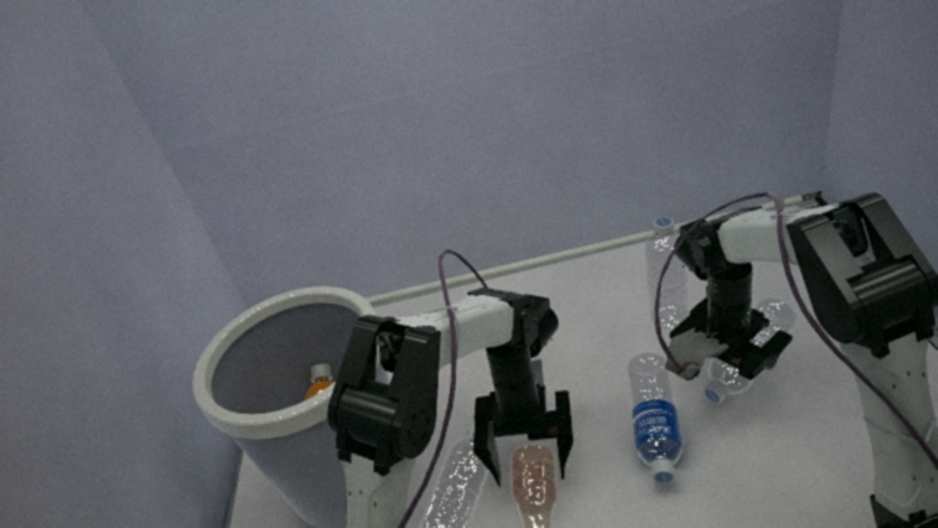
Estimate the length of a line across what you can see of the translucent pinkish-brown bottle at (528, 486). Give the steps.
Real size ≈ 6.1 cm
Edges: (511, 486), (556, 486)
Size in the image = 556 − 511 = 45 px
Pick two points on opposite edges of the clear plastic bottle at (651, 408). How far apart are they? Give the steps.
Real size ≈ 6.4 cm
Edges: (631, 412), (676, 405)
Size in the image = √((676 − 631)² + (412 − 405)²) = 46 px
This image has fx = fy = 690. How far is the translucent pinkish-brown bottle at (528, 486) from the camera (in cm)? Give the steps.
Distance = focal length × real size ÷ size in the image = 690 × 6.1 ÷ 45 = 93.5 cm
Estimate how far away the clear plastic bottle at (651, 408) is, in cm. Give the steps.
Distance = focal length × real size ÷ size in the image = 690 × 6.4 ÷ 46 = 96.0 cm
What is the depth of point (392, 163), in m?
1.279
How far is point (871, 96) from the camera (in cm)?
117.1
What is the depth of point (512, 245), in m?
1.416
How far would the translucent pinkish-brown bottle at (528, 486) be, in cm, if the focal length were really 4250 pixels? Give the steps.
Distance = focal length × real size ÷ size in the image = 4250 × 6.1 ÷ 45 = 576.1 cm
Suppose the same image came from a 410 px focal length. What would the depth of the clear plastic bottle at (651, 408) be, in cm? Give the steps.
Distance = focal length × real size ÷ size in the image = 410 × 6.4 ÷ 46 = 57.0 cm
